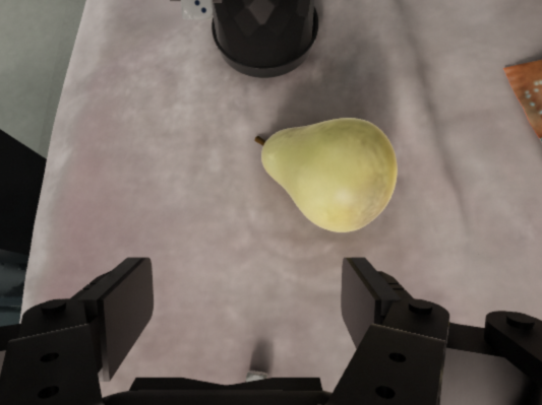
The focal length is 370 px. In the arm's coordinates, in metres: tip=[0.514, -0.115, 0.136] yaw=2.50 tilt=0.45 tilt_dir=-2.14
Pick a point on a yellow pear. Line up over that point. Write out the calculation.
Yellow pear: at (343, 171)
Going straight down, the gripper lands at: (262, 297)
Offset right in the picture ≈ 0.047 m
Offset up in the picture ≈ 0.065 m
Picture right, in the arm's axes = (cos(yaw), sin(yaw)) = (cos(2.50), sin(2.50)) = (-0.801, 0.598)
Picture up, in the arm's axes = (-sin(yaw), cos(yaw)) = (-0.598, -0.801)
Move = offset right · picture right + offset up · picture up = 0.047 · (-0.801, 0.598) + 0.065 · (-0.598, -0.801) = (-0.077, -0.024) m
Target = tip + move = (0.514, -0.115) + (-0.077, -0.024) = (0.437, -0.139) m
Length of the move = √((-0.077)² + (-0.024)²) = 0.081 m
Already lined up (within 0.02 m)? 0.081 ≥ 0.02, so no
